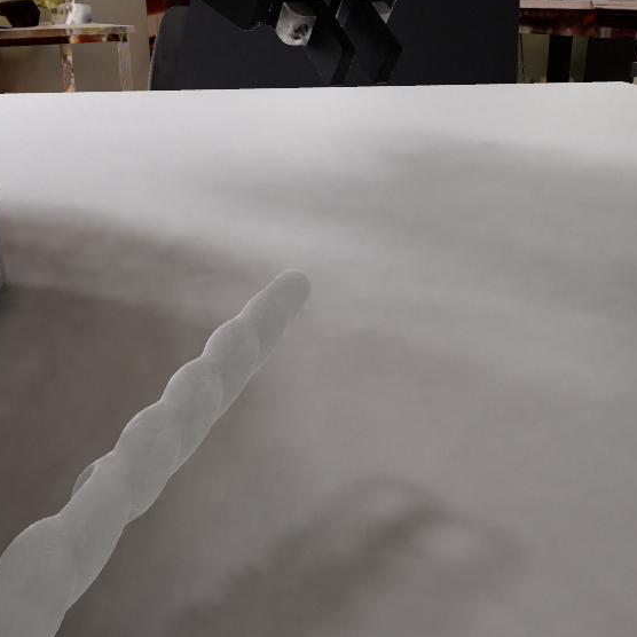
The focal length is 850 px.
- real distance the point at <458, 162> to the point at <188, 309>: 0.289 meters
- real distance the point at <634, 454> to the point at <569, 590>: 0.057 meters
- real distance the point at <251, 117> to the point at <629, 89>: 0.421 meters
